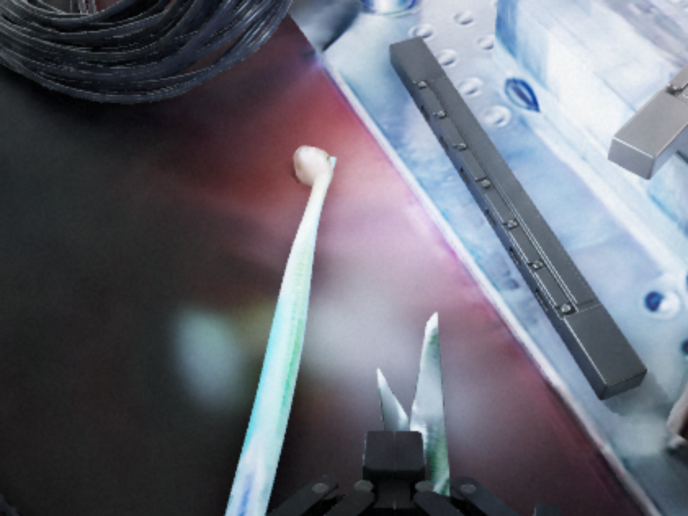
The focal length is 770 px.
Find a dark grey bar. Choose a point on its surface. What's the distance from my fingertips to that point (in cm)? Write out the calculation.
Where the fingertips would meet: pixel (393, 451), depth ~ 21.1 cm
Dark grey bar: pixel (553, 263), depth ~ 30.8 cm
Ahead = object depth - fingertip depth = 30.8 - 21.1 = 9.7 cm
Right of the fingertips ~ 6.4 cm
Down from the fingertips ~ -5.5 cm
Total distance = sqrt(ahead**2 + right**2 + down**2) = sqrt(9.7**2 + 6.4**2 + (-5.5)**2) = 12.9 cm
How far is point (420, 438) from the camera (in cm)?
19.9
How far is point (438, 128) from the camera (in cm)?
35.9
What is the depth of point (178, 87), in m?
0.367
